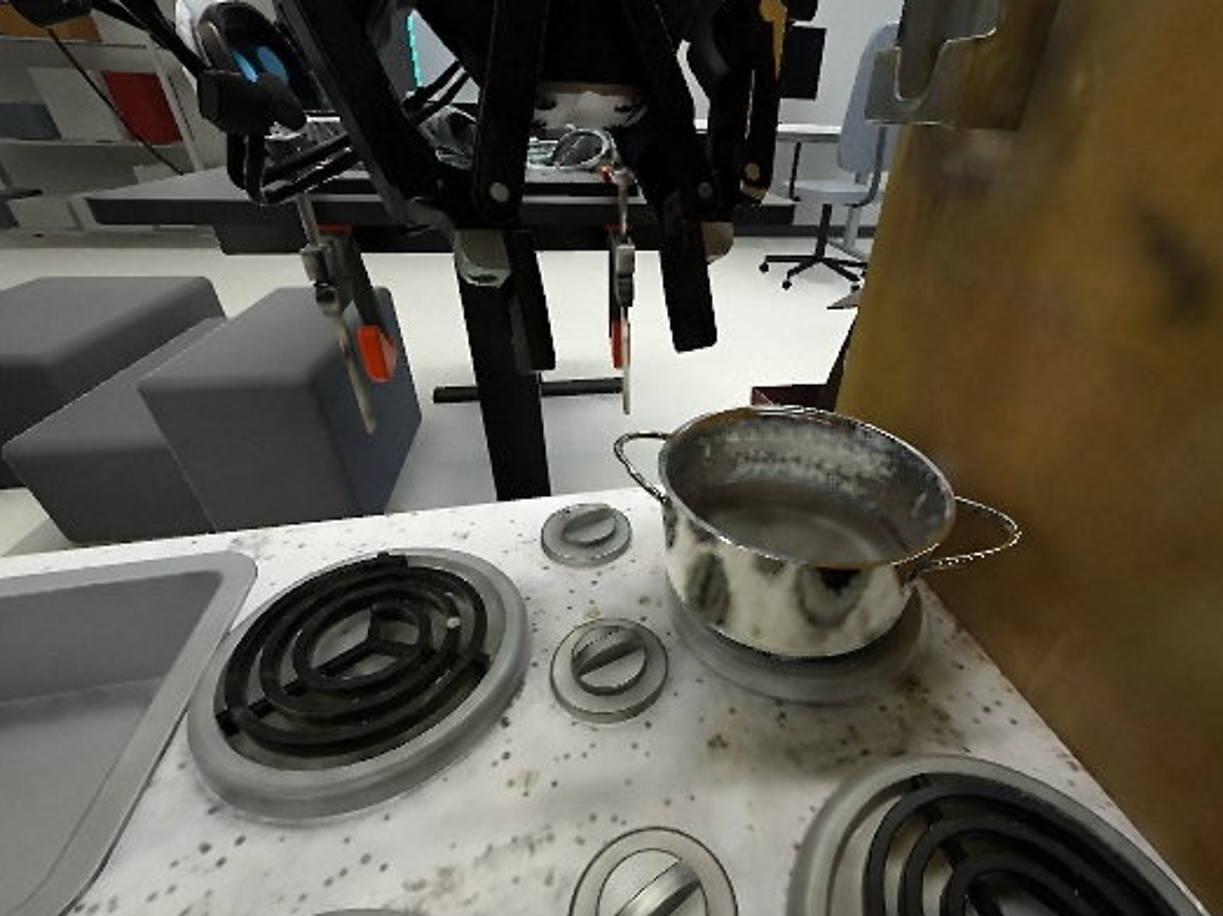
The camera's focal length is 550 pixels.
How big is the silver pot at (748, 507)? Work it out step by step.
Real size ≈ 13.5 cm
Opposite edges: (667, 573), (927, 458)
Size in pixels = sqrt((927 - 667)^2 + (573 - 458)^2) = 284 px
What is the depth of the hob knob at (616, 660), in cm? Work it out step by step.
Real size ≈ 3.3 cm
Opposite edges: (569, 660), (646, 660)
Size in pixels = 646 - 569 = 77 px
Distance = focal length * real size / size in pixels = 550 * 3.3 / 77 = 23.6 cm
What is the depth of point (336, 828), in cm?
19.1
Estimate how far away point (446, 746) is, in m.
0.21
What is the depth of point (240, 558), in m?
0.29
